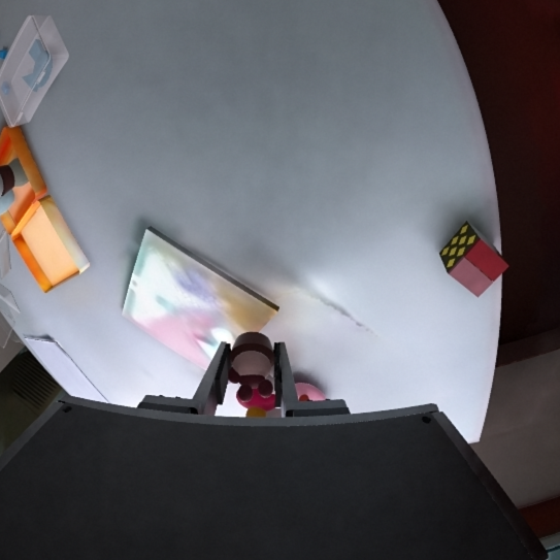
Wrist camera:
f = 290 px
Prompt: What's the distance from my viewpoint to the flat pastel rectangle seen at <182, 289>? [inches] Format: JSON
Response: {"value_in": 9.6}

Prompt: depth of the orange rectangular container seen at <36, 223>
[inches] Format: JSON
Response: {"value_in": 10.2}

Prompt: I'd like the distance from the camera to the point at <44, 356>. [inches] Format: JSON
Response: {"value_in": 20.0}

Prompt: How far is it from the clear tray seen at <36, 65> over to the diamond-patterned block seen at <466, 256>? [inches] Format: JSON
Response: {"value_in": 13.1}

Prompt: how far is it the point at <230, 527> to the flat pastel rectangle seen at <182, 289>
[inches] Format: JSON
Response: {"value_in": 8.2}

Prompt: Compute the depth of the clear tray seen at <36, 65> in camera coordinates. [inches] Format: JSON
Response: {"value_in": 5.0}

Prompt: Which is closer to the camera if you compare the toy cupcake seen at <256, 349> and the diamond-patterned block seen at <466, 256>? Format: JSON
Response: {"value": "diamond-patterned block"}

